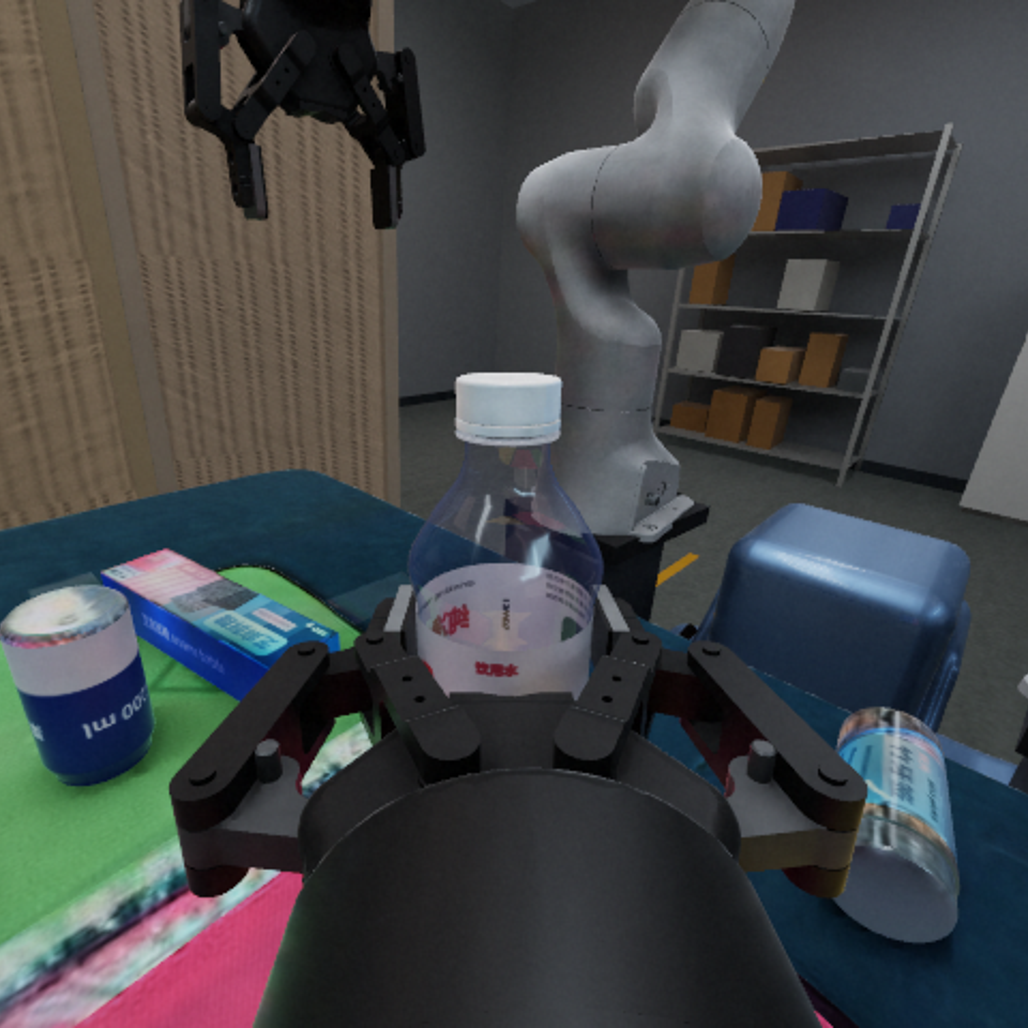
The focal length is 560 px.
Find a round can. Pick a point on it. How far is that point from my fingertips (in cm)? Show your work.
Where the fingertips would meet: pixel (503, 611), depth ≈ 20.6 cm
Round can: pixel (63, 645), depth ≈ 27.5 cm
Forward = object depth − fingertip depth = 27.5 − 20.6 = 6.9 cm
Right of the fingertips ≈ -21.5 cm
Down from the fingertips ≈ 2.9 cm
Distance = √(forward² + right² + down²) = √(6.9² + (-21.5)² + 2.9²) = 22.8 cm
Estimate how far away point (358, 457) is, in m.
1.29
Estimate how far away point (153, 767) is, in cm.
32.5
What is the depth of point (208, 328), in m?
1.03
